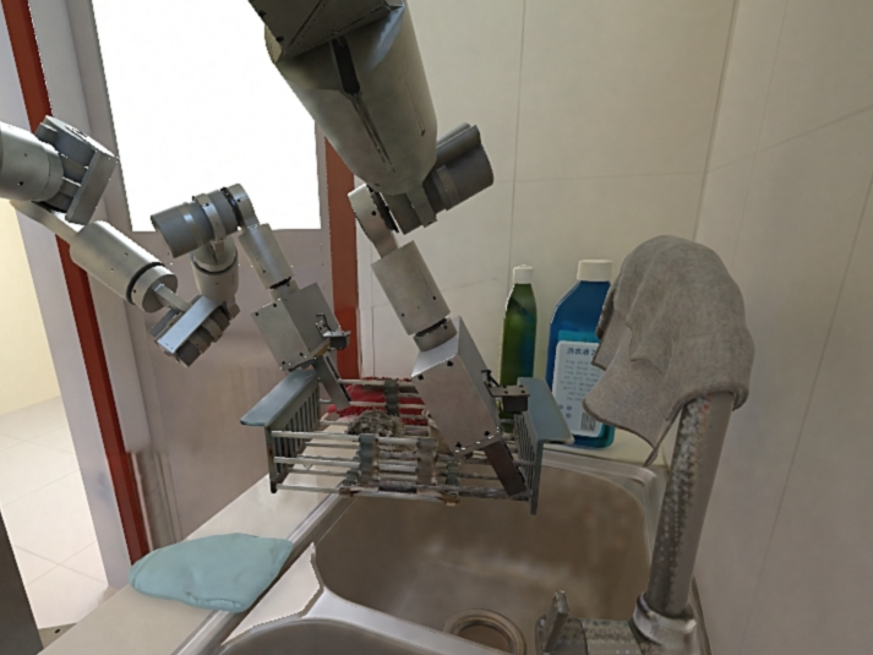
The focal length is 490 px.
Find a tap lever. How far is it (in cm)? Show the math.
Position in the image: (554, 645)
Opposite edges: (535, 637), (583, 637)
Size in pixels = 583 - 535 = 48 px
Physical size ≈ 3.4 cm
Depth = focal length · physical size / size in pixels = 490 · 3.4 / 48 = 34.7 cm
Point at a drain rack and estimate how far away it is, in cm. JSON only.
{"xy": [283, 427], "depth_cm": 57.3}
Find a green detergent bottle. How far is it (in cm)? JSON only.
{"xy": [518, 314], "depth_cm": 72.6}
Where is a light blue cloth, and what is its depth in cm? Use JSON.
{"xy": [224, 558], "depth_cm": 48.5}
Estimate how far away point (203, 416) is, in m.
1.337
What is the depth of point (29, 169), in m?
0.790
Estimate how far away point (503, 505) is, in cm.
74.8
